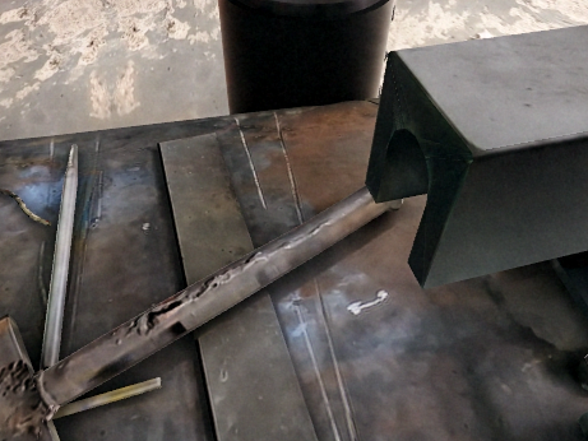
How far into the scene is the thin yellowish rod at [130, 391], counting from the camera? 10 inches
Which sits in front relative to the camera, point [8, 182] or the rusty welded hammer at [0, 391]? The rusty welded hammer at [0, 391]
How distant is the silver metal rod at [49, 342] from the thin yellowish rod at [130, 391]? 2 inches
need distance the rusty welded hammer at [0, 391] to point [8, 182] 8 inches
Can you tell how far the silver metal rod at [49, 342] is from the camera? 11 inches
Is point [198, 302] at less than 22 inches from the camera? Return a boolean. True
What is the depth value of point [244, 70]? 18 inches
